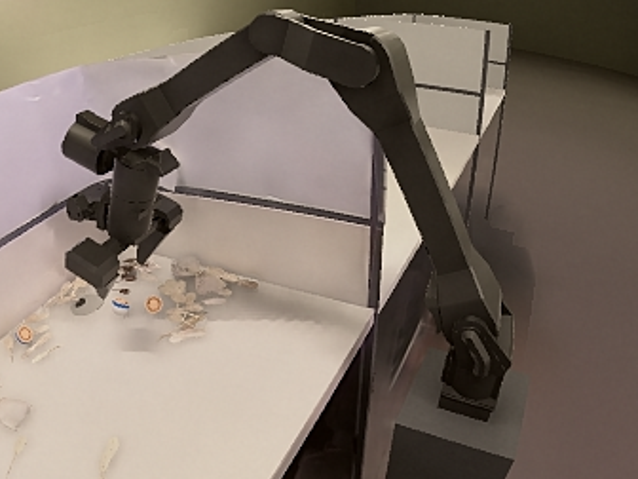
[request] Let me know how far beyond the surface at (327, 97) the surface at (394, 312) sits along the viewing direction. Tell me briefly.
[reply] by 1335 millimetres
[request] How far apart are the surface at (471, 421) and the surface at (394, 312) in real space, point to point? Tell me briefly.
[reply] Looks like 1396 millimetres.
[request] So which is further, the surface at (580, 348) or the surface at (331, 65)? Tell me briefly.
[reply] Farther: the surface at (580, 348)
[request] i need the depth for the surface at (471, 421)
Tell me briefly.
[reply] Depth: 491 millimetres.
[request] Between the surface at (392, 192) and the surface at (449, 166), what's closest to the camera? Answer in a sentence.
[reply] The surface at (392, 192) is closer to the camera.
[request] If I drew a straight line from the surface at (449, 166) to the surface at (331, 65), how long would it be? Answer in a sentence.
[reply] It's about 895 millimetres.
